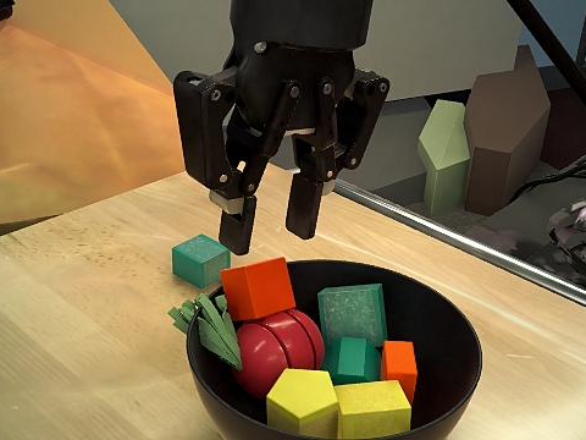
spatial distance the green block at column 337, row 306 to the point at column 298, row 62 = 16 cm
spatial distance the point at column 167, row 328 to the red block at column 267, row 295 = 12 cm
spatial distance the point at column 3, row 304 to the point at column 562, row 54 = 89 cm
